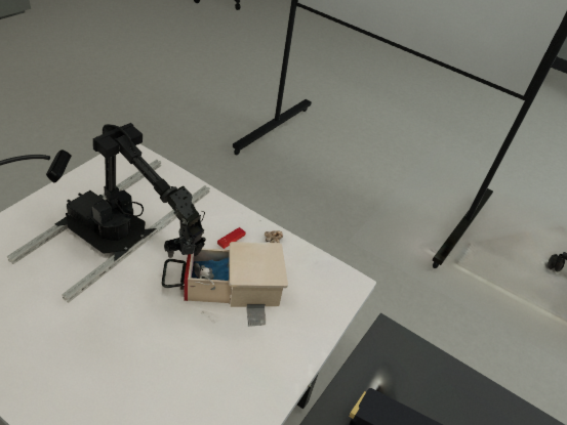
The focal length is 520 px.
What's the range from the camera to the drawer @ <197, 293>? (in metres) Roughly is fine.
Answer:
about 1.4 metres
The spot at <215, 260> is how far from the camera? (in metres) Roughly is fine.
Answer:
about 1.4 metres
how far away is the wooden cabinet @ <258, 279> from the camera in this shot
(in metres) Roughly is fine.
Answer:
about 1.3 metres
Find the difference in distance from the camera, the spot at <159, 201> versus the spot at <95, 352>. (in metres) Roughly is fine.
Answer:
about 0.4 metres
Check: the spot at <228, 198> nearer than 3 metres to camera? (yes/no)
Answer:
yes
